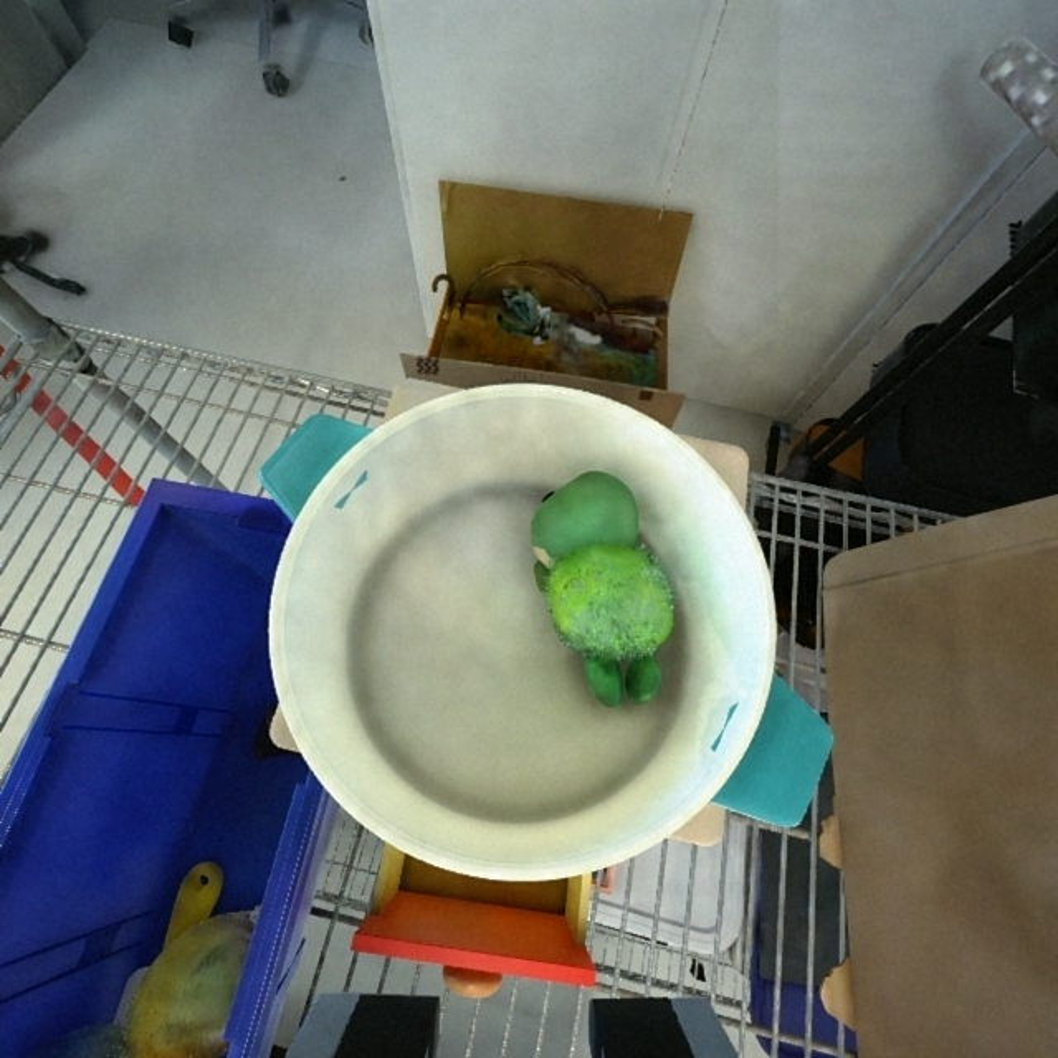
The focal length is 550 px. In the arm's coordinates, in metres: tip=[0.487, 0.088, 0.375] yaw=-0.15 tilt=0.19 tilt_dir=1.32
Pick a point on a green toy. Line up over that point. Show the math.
Green toy: at (627, 615)
Going straight down, the gripper lands at: (504, 809)
Gap right in the picture ≈ 0.034 m
Gap up in the picture ≈ 0.074 m
Picture right, in the arm's axes = (cos(yaw), sin(yaw)) = (cos(-0.15), sin(-0.15)) = (0.989, -0.149)
Picture up, in the arm's axes = (-sin(yaw), cos(yaw)) = (0.149, 0.989)
Move = gap right × picture right + gap up × picture up = 0.034 × (0.989, -0.149) + 0.074 × (0.149, 0.989) = (0.045, 0.068) m
Goal = tip + move = (0.487, 0.088) + (0.045, 0.068) = (0.532, 0.156) m
Distance to move = √(0.045² + 0.068²) = 0.082 m
Already lined up (within 0.02 m)? 0.082 ≥ 0.02, so no
